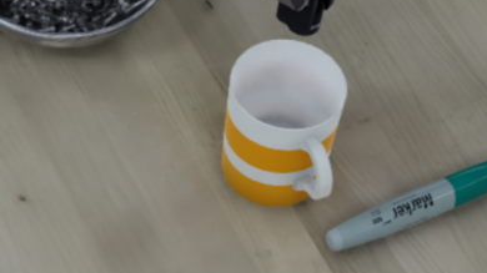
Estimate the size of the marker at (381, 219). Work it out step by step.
Actual size ~ 9.0 cm
Endpoints: (327, 242), (454, 190)
Size in pixels = sqrt((454 - 327)**2 + (242 - 190)**2) = 137 px
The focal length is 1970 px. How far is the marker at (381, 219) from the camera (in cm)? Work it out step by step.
Depth = focal length * actual size / size in pixels = 1970 * 9.0 / 137 = 129.4 cm
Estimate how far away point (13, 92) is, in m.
1.267
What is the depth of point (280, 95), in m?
1.253
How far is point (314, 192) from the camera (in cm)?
118.5
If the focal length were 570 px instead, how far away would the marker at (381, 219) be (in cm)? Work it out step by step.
Depth = focal length * actual size / size in pixels = 570 * 9.0 / 137 = 37.4 cm
